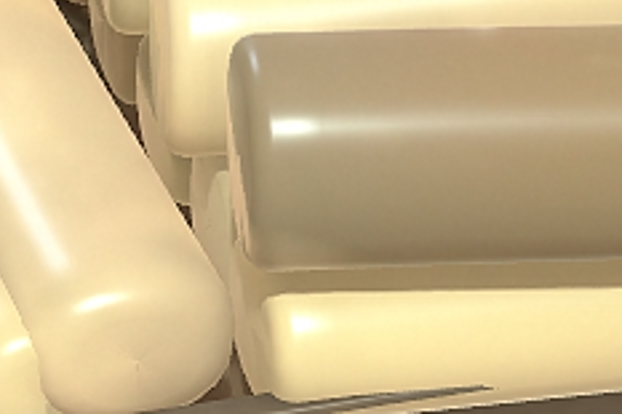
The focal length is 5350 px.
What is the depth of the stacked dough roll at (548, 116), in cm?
117.4
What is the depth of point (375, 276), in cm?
117.0
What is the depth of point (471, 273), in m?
1.17
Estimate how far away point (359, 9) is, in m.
1.20
